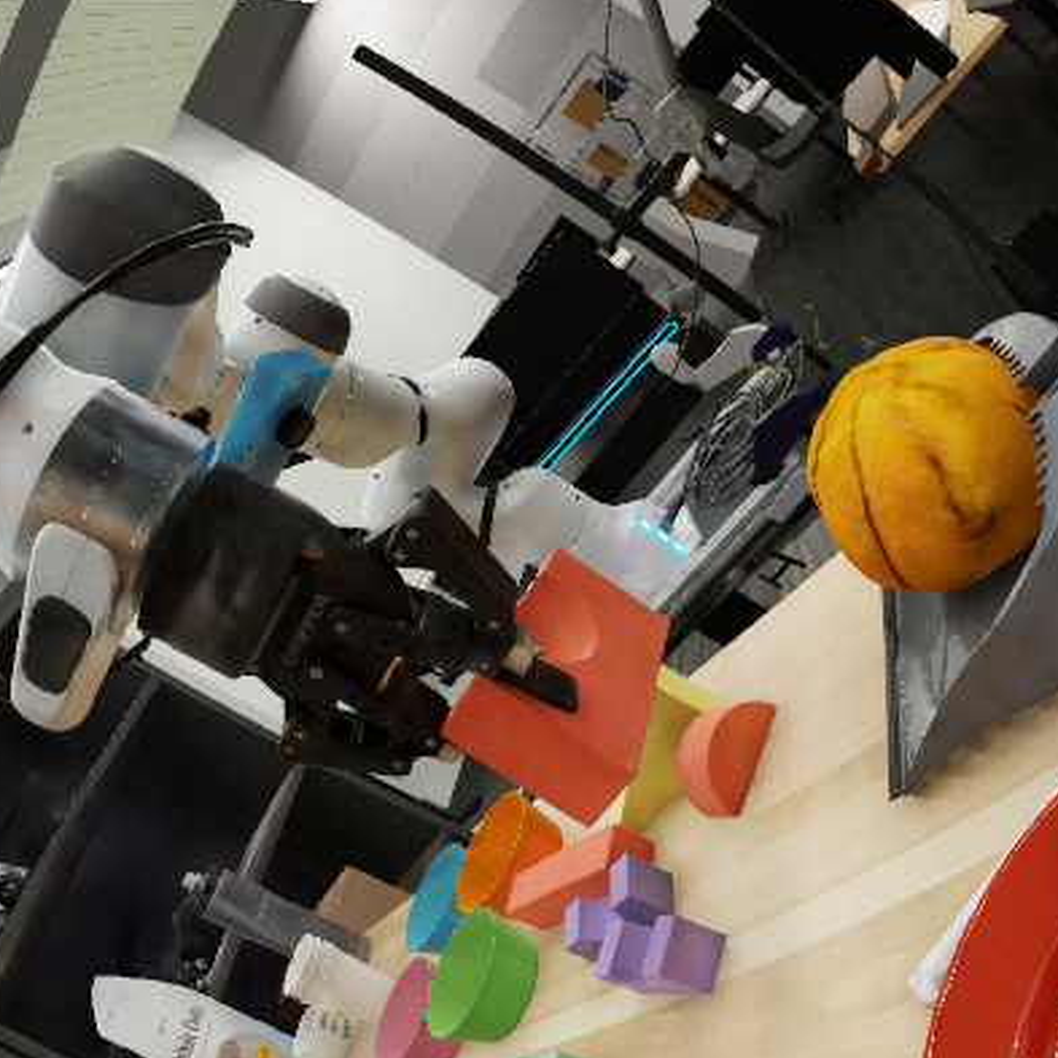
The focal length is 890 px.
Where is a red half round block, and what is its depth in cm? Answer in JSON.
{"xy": [720, 755], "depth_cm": 55.6}
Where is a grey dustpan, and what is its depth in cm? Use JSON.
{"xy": [1016, 625], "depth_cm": 35.4}
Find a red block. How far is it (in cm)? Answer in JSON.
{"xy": [526, 741], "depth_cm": 35.4}
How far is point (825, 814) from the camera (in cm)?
48.4
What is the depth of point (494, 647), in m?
0.343
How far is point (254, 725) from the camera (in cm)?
190.2
